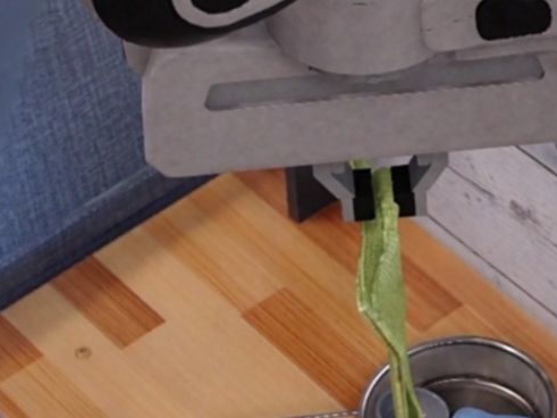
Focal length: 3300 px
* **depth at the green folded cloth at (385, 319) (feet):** 5
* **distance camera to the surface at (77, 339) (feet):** 6
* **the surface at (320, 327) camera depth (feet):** 6
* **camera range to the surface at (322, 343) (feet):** 6
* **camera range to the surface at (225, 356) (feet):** 6
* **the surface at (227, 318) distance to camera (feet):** 6
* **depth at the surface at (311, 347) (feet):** 6
